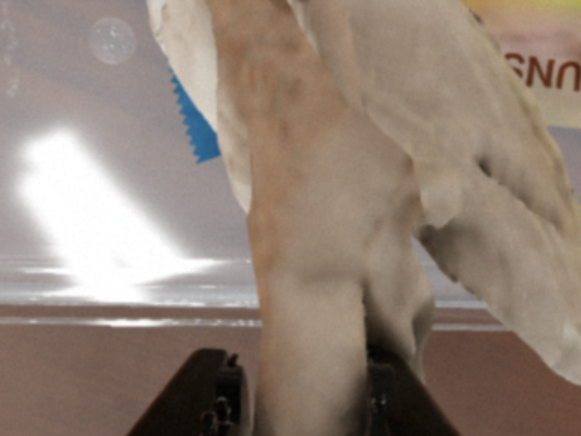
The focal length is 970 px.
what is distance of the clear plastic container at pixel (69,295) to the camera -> 8.1 inches
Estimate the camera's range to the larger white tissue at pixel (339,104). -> 3.3 inches
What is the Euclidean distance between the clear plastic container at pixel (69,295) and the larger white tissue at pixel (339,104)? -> 5.3 inches
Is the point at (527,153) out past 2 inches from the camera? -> yes
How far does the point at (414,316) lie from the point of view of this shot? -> 3.3 inches
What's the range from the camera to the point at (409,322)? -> 3.2 inches
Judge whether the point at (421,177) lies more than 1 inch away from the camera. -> yes
